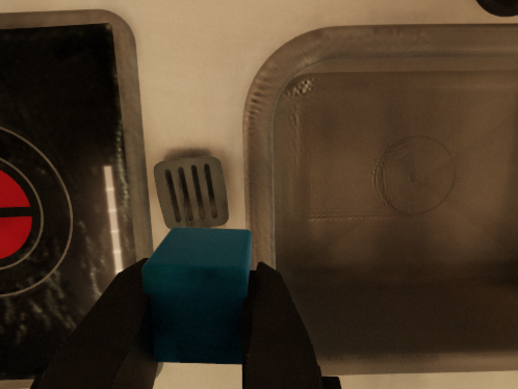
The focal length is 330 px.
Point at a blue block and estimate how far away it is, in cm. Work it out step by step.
Position in the image: (216, 269)
Endpoints: (145, 293), (246, 296)
Apparent size = √((246 − 145)² + (296 − 293)²) = 101 px
Actual size ≈ 2.8 cm
Distance from the camera = focal length × actual size / apparent size = 330 × 2.8 / 101 = 9.1 cm
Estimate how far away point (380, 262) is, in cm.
24.5
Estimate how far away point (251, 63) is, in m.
0.154
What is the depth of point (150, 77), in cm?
15.5
